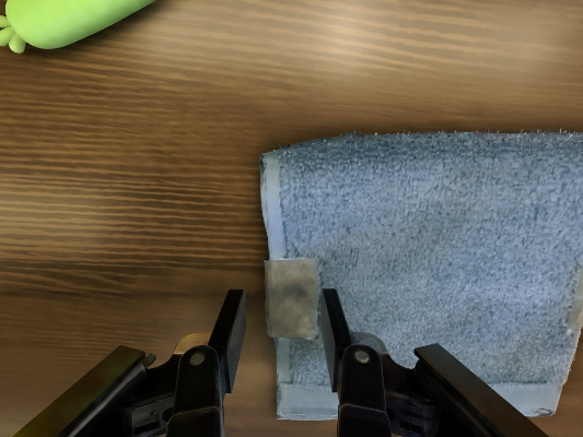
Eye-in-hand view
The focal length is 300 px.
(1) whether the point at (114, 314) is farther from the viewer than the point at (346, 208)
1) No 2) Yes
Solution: 2
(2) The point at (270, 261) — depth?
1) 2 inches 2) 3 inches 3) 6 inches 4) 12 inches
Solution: 3
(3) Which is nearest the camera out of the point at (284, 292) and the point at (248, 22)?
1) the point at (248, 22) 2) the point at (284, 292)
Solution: 1
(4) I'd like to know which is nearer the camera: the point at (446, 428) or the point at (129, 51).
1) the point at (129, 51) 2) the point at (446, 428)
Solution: 2
